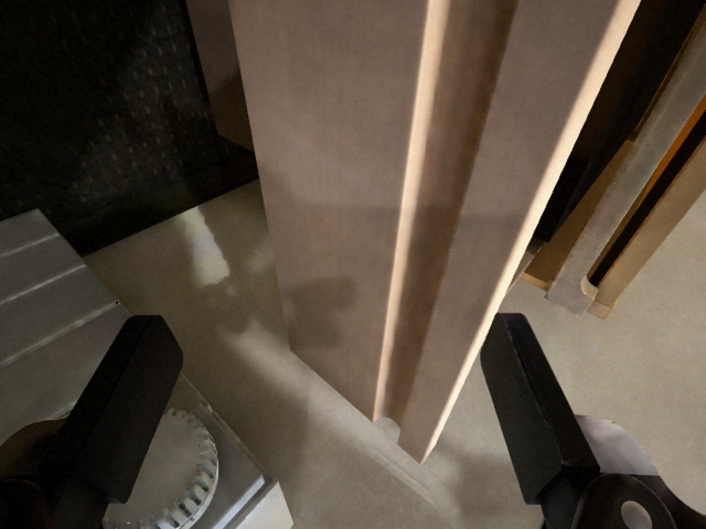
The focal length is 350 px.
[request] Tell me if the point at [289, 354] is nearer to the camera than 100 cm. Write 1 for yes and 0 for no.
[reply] 1
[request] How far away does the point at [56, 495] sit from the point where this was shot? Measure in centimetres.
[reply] ~6.1 cm
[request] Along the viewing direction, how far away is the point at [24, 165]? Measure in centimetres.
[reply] ~51.2 cm
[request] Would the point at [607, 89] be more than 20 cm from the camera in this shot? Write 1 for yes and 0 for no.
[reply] 1
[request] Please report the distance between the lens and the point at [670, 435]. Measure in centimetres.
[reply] ~36.4 cm
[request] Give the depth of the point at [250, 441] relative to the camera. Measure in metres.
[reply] ~0.347 m
